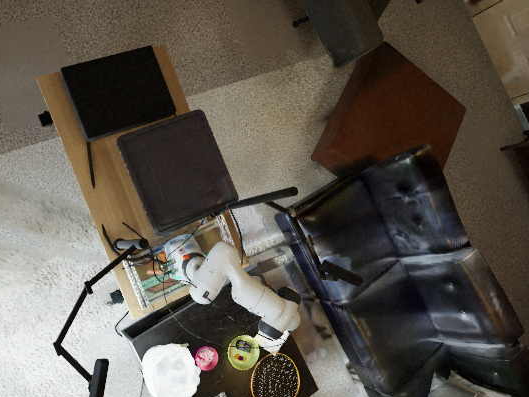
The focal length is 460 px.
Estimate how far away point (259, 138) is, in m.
3.144
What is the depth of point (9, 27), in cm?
266.8
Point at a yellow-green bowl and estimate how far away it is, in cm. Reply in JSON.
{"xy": [246, 365], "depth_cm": 251.2}
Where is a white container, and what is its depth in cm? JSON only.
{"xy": [161, 377], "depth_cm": 225.4}
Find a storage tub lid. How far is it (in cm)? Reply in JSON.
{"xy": [187, 147], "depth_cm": 202.1}
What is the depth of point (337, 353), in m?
3.170
